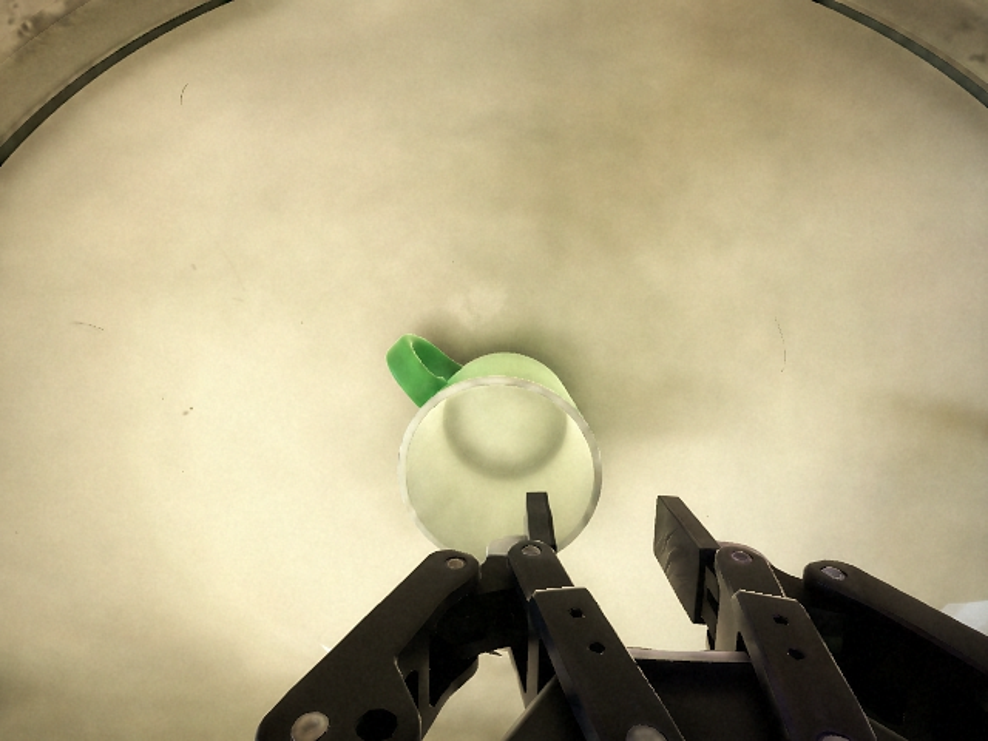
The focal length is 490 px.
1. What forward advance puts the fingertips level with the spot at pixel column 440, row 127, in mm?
Close to 78 millimeters.
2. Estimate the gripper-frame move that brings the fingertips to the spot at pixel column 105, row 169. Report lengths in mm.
188 millimeters to the left, 123 millimeters up and 38 millimeters forward.
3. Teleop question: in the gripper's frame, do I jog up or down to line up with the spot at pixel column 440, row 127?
It's up.
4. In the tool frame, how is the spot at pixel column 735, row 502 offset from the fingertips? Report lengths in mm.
It's 90 millimeters to the right, 35 millimeters down and 91 millimeters forward.
